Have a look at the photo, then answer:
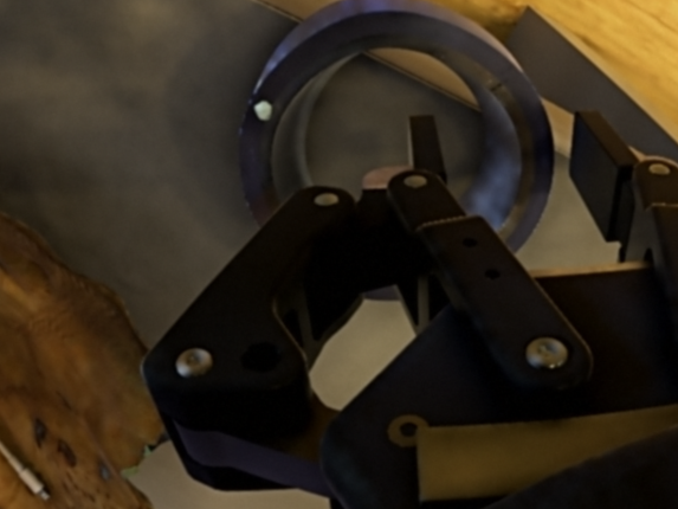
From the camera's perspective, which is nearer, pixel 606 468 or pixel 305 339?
pixel 606 468

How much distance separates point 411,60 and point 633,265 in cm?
12.8

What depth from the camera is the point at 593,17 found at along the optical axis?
2.754ft

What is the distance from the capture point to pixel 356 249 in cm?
11.9

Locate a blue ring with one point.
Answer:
[517,117]

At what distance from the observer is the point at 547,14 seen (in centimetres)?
84.7

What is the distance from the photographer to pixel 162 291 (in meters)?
0.241

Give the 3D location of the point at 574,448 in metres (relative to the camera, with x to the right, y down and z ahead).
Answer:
(0.027, 0.024, 0.065)

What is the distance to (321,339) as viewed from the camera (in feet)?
0.388

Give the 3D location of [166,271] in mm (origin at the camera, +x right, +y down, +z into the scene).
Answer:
(-69, 8, 235)

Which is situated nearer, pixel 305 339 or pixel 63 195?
pixel 305 339

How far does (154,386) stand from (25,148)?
17.2 cm

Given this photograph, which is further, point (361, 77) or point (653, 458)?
point (361, 77)

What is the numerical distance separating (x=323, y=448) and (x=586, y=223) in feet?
0.537

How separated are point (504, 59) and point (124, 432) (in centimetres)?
19.5

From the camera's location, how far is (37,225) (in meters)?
0.231

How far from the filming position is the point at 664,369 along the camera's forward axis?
7.5 centimetres

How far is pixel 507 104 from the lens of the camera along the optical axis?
0.520ft
